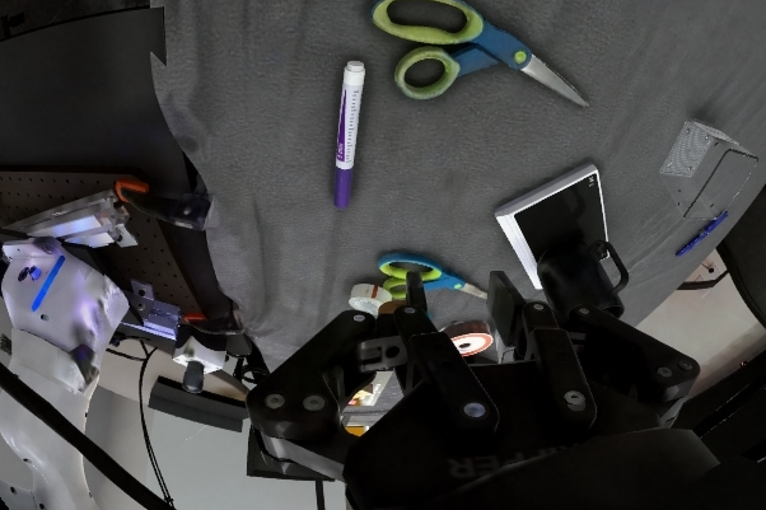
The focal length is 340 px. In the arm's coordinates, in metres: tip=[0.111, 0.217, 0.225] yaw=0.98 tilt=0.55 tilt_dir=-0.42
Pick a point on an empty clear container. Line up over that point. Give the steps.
Empty clear container: at (694, 169)
Where the gripper would land: (414, 127)
Offset right in the picture: about 0.305 m
Offset up in the picture: about -0.002 m
Picture right, in the arm's axes = (cos(yaw), sin(yaw)) = (cos(0.98), sin(0.98)) = (0.557, 0.830)
Picture up, in the arm's axes = (-sin(yaw), cos(yaw)) = (-0.830, 0.557)
Move = offset right * picture right + offset up * picture up = 0.305 * (0.557, 0.830) + (-0.002) * (-0.830, 0.557) = (0.172, 0.252) m
Goal = tip + move = (0.111, 0.217) + (0.172, 0.252) = (0.283, 0.469) m
Distance to move = sqrt(0.172^2 + 0.252^2) = 0.305 m
Lined up to begin with (within 0.02 m)? 0.305 >= 0.02, so no
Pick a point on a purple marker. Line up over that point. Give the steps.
Purple marker: at (349, 106)
Where the gripper would land: (414, 127)
Offset right in the picture: about -0.053 m
Offset up in the picture: about 0.029 m
Picture right, in the arm's axes = (cos(yaw), sin(yaw)) = (cos(0.98), sin(0.98)) = (0.557, 0.830)
Picture up, in the arm's axes = (-sin(yaw), cos(yaw)) = (-0.830, 0.557)
Move = offset right * picture right + offset up * picture up = -0.053 * (0.557, 0.830) + 0.029 * (-0.830, 0.557) = (-0.054, -0.028) m
Goal = tip + move = (0.111, 0.217) + (-0.054, -0.028) = (0.057, 0.189) m
Distance to move = sqrt((-0.054)^2 + (-0.028)^2) = 0.061 m
Lined up to begin with (within 0.02 m)? 0.061 >= 0.02, so no
